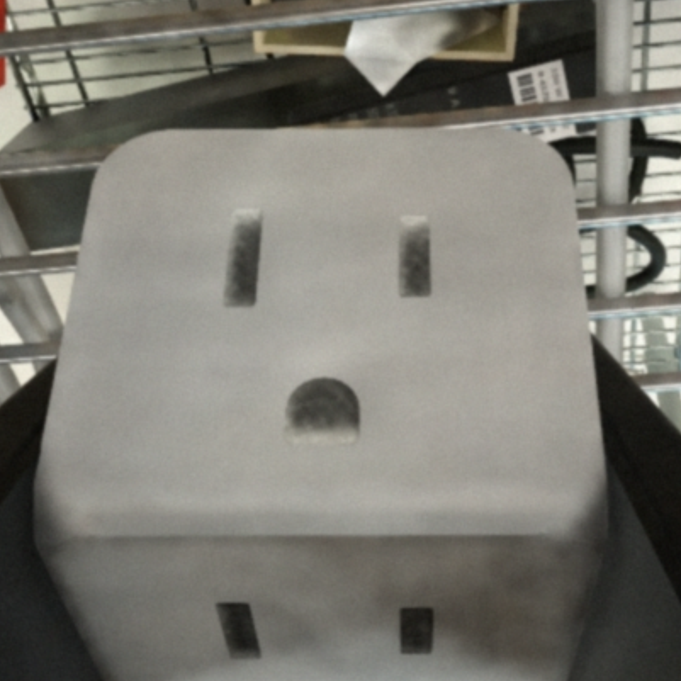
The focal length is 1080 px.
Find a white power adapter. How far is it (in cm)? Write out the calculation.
Location: (260, 406)
Edge pixels: (47, 412), (599, 412)
Apparent size = 599 − 47 = 552 px
Actual size ≈ 3.7 cm
Distance = focal length × actual size / apparent size = 1080 × 3.7 / 552 = 7.2 cm
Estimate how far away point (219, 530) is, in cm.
6.8
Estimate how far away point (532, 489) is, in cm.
7.0
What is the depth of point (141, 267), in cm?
8.0
